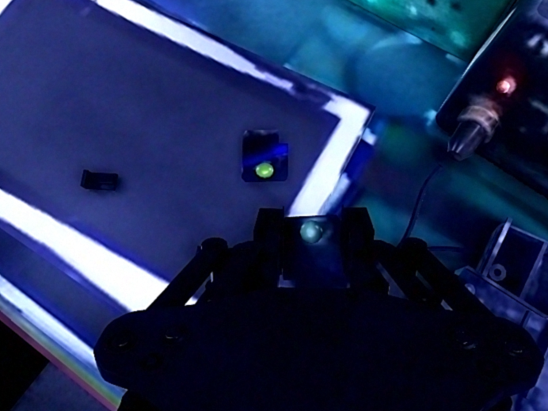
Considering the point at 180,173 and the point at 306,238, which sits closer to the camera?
the point at 306,238

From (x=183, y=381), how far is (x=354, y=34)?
243mm

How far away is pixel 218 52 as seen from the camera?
0.824ft

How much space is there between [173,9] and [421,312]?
258mm

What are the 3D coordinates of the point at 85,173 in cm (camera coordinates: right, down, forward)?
(-10.0, -1.7, 22.9)

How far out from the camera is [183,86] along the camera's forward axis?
0.247 meters

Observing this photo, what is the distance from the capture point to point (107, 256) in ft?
0.737

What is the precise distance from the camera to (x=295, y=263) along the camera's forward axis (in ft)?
0.511

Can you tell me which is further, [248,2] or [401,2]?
[248,2]

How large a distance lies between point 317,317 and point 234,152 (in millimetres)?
156

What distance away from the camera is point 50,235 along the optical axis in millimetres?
230

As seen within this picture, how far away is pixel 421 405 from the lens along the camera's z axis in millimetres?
72

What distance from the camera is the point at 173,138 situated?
0.784ft

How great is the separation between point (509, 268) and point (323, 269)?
12.0 centimetres

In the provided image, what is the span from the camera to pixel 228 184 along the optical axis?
230 mm

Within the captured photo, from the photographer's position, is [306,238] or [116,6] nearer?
[306,238]

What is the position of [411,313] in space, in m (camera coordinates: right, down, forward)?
(0.031, 0.024, 0.092)
